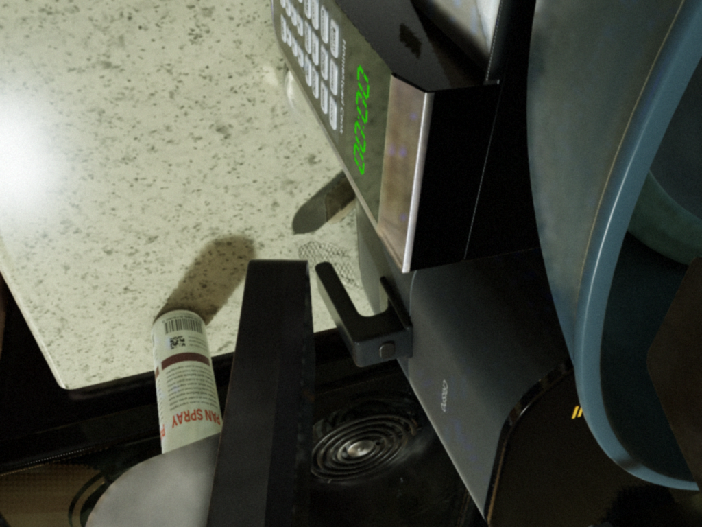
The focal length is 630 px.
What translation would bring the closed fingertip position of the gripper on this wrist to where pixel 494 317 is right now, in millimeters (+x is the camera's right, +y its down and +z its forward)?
(71, 29, 304)

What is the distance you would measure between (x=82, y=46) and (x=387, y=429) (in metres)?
0.53

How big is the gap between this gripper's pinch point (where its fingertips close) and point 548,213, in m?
0.05

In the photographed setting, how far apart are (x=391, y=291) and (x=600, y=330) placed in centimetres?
41.2

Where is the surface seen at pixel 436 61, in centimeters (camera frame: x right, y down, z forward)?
(3.2, -7.6, 23.6)

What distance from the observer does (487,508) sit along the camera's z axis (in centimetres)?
44.7

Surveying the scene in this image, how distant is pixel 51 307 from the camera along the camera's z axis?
0.57 m

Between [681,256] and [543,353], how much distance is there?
14.1 cm

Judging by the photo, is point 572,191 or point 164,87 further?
point 164,87

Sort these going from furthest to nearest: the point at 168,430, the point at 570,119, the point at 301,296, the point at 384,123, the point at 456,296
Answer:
the point at 168,430 → the point at 456,296 → the point at 384,123 → the point at 570,119 → the point at 301,296

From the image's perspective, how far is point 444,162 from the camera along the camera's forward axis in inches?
9.44

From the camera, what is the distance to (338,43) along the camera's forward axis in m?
0.28

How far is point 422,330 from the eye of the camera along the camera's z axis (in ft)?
1.56

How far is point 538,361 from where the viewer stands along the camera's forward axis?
361 mm

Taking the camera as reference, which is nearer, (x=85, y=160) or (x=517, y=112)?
(x=517, y=112)

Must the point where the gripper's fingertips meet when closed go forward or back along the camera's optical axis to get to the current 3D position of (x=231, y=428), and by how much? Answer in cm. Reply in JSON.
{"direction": "back", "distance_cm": 2.9}

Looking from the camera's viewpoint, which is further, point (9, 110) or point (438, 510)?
point (438, 510)

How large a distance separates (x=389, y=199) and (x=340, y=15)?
0.09 m

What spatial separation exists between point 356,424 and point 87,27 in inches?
19.85

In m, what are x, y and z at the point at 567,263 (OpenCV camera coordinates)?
(0.040, 0.000, 0.116)

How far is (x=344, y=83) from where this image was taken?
0.29 metres

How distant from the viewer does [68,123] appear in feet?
1.53

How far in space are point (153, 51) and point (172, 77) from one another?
0.02m

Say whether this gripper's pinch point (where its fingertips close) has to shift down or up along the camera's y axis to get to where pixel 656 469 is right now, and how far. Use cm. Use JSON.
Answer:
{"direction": "down", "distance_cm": 5.0}

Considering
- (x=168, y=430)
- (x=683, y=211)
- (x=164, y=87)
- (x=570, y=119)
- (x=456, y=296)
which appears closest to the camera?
(x=570, y=119)

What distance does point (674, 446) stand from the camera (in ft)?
0.62

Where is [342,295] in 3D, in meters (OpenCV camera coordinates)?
(-0.007, 0.027, 0.527)
